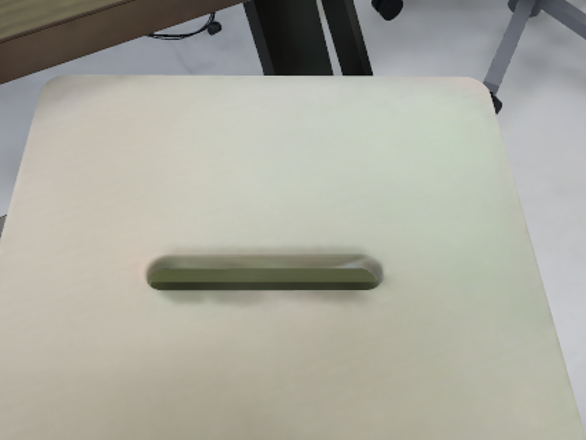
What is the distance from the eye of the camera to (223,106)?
0.613 feet

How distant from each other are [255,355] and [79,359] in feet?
0.139

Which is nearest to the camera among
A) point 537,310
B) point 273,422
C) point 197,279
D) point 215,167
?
point 273,422

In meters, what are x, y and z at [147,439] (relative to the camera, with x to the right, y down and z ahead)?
(-0.033, 0.049, 0.128)

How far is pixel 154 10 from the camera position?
19.6 centimetres

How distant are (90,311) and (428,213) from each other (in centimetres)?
9.5

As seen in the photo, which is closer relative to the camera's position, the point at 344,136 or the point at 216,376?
the point at 216,376

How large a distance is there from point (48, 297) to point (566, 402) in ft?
0.421

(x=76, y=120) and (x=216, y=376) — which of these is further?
(x=76, y=120)

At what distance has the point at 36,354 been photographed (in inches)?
5.41

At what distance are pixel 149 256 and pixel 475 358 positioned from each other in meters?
0.087

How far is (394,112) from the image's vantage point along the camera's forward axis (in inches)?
7.43

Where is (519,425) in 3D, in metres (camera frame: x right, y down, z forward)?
(0.052, 0.047, 0.134)

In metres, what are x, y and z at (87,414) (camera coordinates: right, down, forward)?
(-0.047, 0.044, 0.130)

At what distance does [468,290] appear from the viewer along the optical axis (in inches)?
6.04

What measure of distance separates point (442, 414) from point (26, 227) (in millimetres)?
118

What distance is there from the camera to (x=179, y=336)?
142mm

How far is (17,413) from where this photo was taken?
0.424 ft

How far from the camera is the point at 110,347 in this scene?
0.457 ft

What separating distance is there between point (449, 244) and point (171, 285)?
0.138 m

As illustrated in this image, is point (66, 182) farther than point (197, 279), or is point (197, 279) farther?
point (197, 279)

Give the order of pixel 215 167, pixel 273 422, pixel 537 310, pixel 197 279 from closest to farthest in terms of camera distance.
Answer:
pixel 273 422 < pixel 537 310 < pixel 215 167 < pixel 197 279

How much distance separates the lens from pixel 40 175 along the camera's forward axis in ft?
0.551
